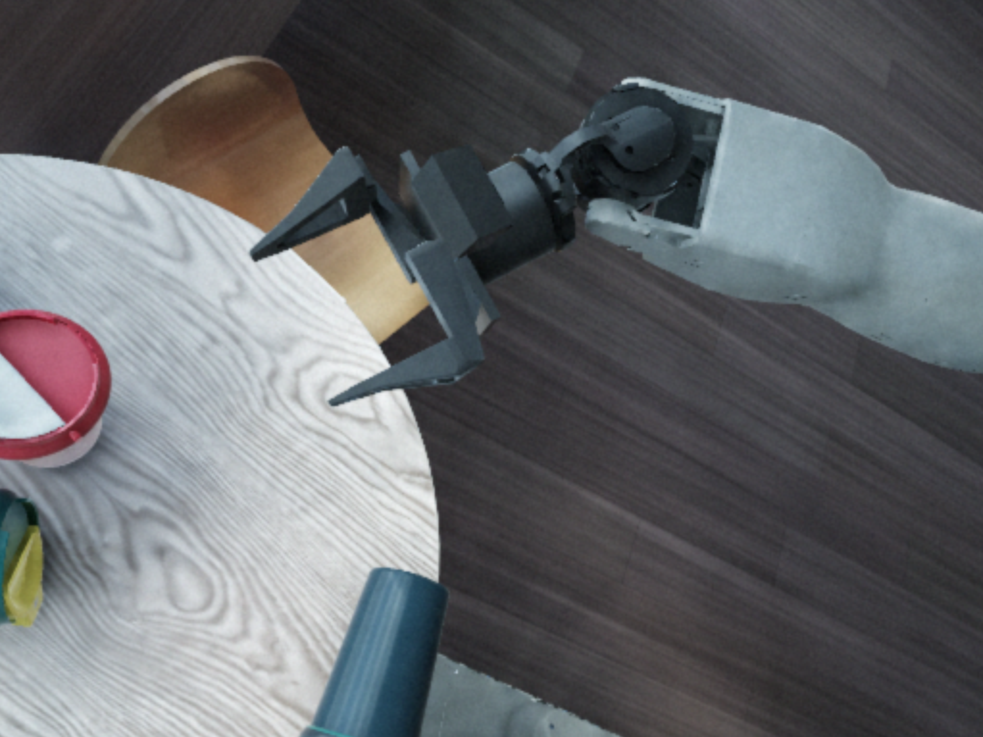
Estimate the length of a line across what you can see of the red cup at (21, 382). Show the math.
Actual size ≈ 8.4 cm
Endpoints: (3, 459), (40, 310)
Size in pixels = √((40 − 3)² + (459 − 310)²) = 154 px
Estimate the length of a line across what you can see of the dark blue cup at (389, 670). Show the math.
Actual size ≈ 7.0 cm
Endpoints: (338, 648), (430, 688)
Size in pixels = √((430 − 338)² + (688 − 648)²) = 100 px
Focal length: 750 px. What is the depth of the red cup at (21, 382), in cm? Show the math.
Distance from the camera = focal length × actual size / size in pixels = 750 × 8.4 / 154 = 40.9 cm
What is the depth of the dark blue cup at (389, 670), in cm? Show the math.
Distance from the camera = focal length × actual size / size in pixels = 750 × 7.0 / 100 = 52.5 cm
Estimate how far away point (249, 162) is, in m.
1.08
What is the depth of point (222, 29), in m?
1.42
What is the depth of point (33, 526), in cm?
49.4
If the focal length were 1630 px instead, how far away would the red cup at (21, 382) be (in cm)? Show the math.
Distance from the camera = focal length × actual size / size in pixels = 1630 × 8.4 / 154 = 88.9 cm
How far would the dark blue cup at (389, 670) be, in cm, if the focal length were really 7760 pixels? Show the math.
Distance from the camera = focal length × actual size / size in pixels = 7760 × 7.0 / 100 = 543.2 cm
